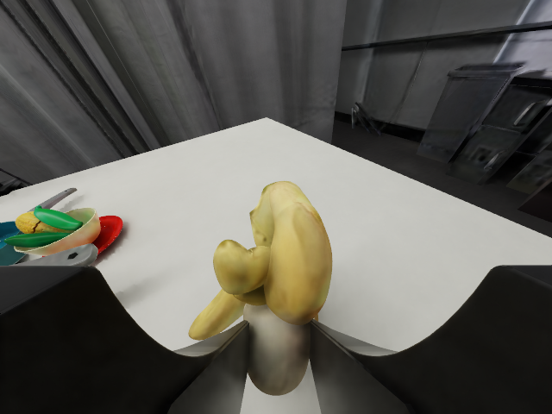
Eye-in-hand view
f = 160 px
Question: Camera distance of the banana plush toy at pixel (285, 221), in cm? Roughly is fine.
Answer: That's 9cm.

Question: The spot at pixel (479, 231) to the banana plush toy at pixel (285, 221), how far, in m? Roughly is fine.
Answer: The distance is about 0.27m.

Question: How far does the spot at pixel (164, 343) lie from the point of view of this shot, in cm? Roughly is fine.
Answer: The spot at pixel (164, 343) sits about 15cm away.

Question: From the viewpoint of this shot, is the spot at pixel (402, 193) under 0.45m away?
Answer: Yes

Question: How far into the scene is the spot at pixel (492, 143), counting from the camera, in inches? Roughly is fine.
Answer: The camera is 46in from the spot at pixel (492, 143).

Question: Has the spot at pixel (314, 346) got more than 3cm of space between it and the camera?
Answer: Yes

